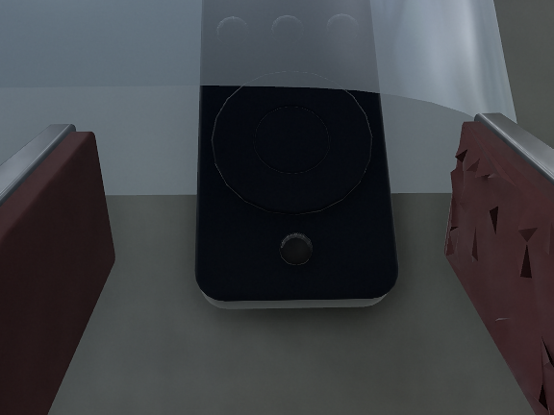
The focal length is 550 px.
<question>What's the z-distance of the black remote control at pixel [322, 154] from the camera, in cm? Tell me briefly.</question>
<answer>The black remote control at pixel [322, 154] sits about 10.5 cm away.</answer>
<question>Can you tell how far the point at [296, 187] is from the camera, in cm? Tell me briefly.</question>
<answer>Its depth is about 10.2 cm.</answer>
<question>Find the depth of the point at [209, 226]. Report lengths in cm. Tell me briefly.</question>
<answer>About 10.0 cm from the camera.</answer>
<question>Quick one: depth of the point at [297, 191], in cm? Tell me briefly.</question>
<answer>Maybe 10.2 cm.</answer>
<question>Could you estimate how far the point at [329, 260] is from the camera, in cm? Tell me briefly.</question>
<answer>Around 9.8 cm.</answer>
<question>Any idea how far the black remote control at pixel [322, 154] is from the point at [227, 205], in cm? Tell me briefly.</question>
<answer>Around 2.1 cm, point to point.</answer>
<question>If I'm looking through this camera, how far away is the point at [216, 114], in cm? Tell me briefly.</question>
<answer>Estimated at 10.8 cm.</answer>
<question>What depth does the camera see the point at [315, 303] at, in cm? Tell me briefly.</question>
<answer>It's 9.9 cm away.</answer>
